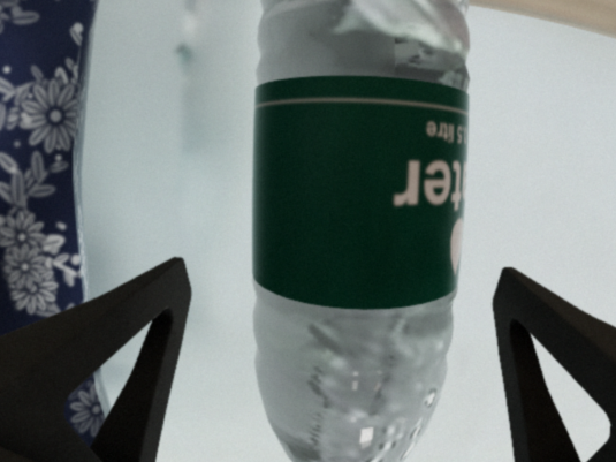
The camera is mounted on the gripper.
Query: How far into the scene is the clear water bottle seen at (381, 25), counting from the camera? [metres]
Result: 0.083 metres.
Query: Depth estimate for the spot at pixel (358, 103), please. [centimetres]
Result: 8.6 centimetres.
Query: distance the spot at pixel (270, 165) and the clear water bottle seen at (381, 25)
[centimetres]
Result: 4.2 centimetres.
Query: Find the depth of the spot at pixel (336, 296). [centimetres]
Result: 9.5 centimetres.
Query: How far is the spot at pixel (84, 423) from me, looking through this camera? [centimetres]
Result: 13.2 centimetres.
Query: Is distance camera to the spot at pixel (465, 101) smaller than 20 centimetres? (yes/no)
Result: Yes.
